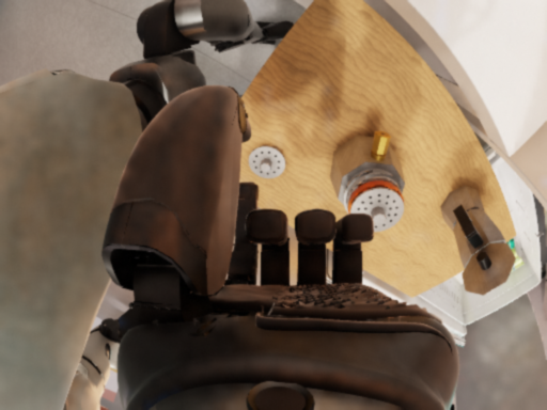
### distance camera the valve located at (385, 138)
a: 18.3cm
b: 83.1cm
c: 30.3cm
d: 50.2cm
a: 18.3cm

### How far does the large ring located at (361, 188) sit from the valve located at (385, 138)?
a: 22.8cm
b: 4.9cm
c: 10.6cm
d: 2.3cm
b: 4.9cm

### So which is further, the spot at (385, 247) or the small jug located at (490, 250)?
a: the small jug located at (490, 250)
b: the spot at (385, 247)
b: the spot at (385, 247)

### How far away from the viewer does the large ring located at (361, 188) sit?
a: 13.5cm
b: 19.2cm
c: 6.8cm
d: 9.6cm
b: 19.2cm

